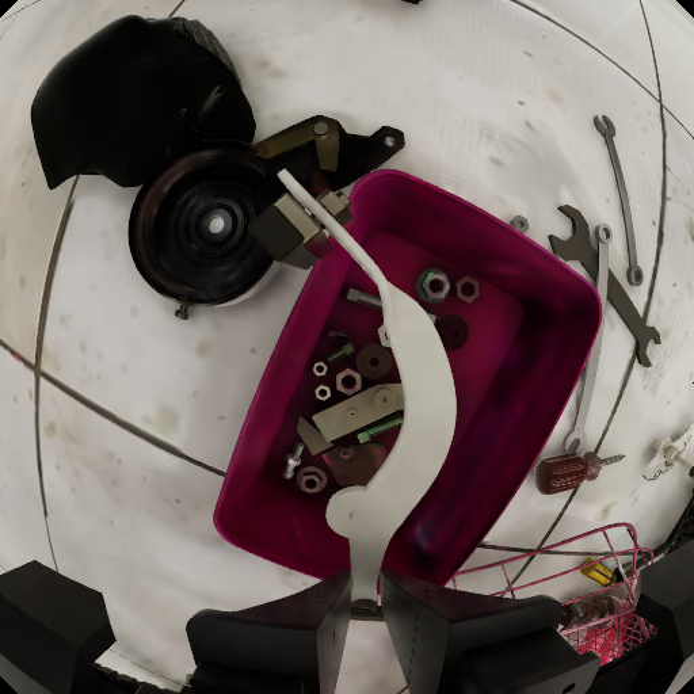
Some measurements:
Between the point at <86, 163> and the small red screwdriver seen at <561, 477>, the one more in the foreground is the point at <86, 163>.
Out of the point at <164, 542> and the black cover seen at <121, 72>, closest to the camera is the black cover seen at <121, 72>.
Seen from the camera, the point at <191, 544> lies at a depth of 22.8 centimetres.
